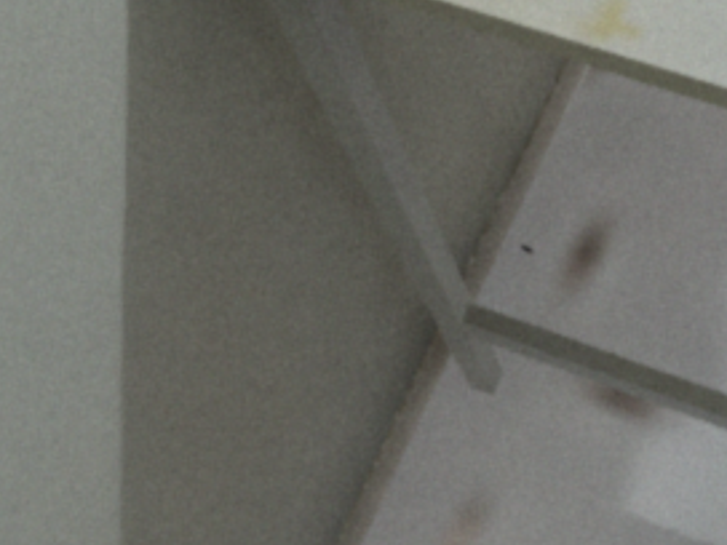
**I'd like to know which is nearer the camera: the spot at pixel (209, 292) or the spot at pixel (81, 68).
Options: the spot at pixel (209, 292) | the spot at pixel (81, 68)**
the spot at pixel (81, 68)

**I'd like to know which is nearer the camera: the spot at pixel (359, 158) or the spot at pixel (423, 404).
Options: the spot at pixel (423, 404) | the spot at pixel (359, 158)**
the spot at pixel (359, 158)

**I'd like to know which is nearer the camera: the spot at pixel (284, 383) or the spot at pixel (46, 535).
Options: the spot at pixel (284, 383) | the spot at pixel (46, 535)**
the spot at pixel (46, 535)

